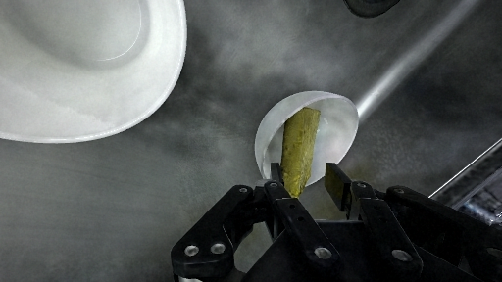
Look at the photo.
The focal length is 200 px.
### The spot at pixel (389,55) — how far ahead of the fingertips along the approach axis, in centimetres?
11.3 cm

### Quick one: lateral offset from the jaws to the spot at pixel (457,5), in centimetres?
18.7 cm to the right

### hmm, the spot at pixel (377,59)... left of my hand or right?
right

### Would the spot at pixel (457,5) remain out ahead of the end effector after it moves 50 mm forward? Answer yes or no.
yes

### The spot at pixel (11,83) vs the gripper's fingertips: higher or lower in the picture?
higher

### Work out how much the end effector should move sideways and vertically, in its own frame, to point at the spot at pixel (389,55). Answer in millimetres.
121 mm to the right, 104 mm up

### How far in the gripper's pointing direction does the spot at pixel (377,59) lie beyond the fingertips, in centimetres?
11.0 cm

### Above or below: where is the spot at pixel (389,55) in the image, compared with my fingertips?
above

